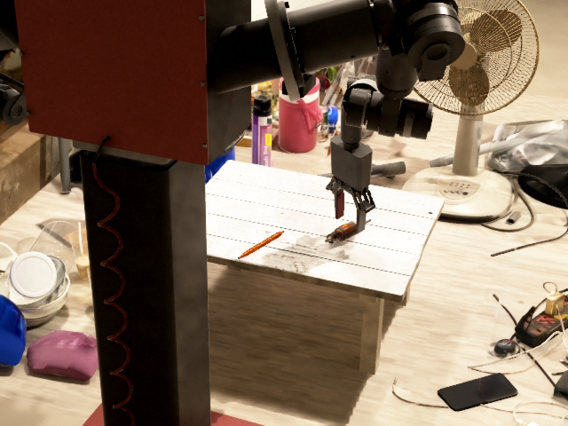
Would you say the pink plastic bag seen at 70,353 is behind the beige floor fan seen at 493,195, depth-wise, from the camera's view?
No.
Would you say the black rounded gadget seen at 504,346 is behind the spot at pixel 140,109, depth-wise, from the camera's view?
Yes.
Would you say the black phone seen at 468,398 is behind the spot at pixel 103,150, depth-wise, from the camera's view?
Yes.
